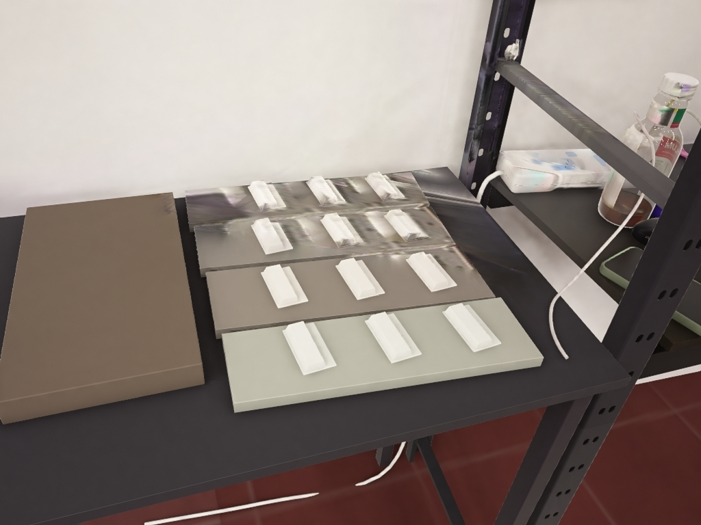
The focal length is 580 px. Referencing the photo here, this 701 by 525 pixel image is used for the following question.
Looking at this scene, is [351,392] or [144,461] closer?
[144,461]

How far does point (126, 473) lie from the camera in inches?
18.47

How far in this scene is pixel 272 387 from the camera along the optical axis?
1.738 ft

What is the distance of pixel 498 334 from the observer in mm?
604

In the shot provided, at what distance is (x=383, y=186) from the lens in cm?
80.2

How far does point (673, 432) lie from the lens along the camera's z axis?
150.0cm

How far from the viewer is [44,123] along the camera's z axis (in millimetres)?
741

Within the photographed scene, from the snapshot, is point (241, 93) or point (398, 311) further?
point (241, 93)

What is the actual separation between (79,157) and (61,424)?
0.415 metres

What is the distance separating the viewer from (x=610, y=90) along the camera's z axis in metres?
0.959

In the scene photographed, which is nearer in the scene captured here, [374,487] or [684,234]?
[684,234]

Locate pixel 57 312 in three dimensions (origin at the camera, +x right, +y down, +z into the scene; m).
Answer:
(-0.285, 0.049, 0.563)

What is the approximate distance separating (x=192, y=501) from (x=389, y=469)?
449 millimetres

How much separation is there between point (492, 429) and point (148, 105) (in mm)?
1135

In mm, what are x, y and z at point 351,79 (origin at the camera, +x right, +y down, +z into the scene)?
(1, -260, 820)

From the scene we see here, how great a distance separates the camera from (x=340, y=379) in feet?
1.781

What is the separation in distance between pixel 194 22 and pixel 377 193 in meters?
0.319
